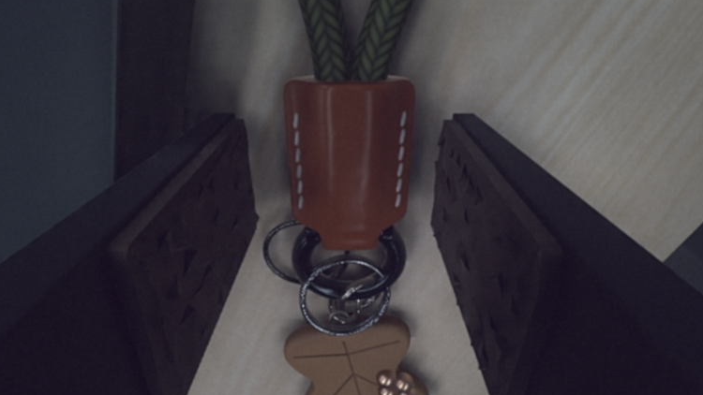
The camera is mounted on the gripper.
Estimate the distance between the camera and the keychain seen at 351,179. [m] 0.078 metres
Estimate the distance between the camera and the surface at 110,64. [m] 0.079 metres
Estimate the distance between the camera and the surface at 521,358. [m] 0.042 metres
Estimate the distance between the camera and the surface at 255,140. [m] 0.088 metres
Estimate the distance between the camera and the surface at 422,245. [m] 0.101 metres
